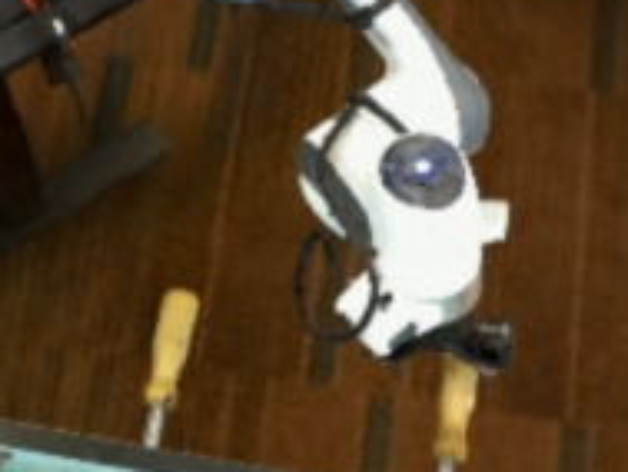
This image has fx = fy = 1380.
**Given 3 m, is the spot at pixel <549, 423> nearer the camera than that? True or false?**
True.

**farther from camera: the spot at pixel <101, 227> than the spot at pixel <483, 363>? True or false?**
True.

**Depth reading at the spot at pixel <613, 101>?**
2.49 m.

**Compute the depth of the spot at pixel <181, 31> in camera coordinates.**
2.48 m.

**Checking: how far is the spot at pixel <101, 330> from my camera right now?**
2.27 m.

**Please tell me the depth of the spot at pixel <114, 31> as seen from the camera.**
2.47 m.

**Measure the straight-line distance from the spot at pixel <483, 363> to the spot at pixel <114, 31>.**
1.34 m.

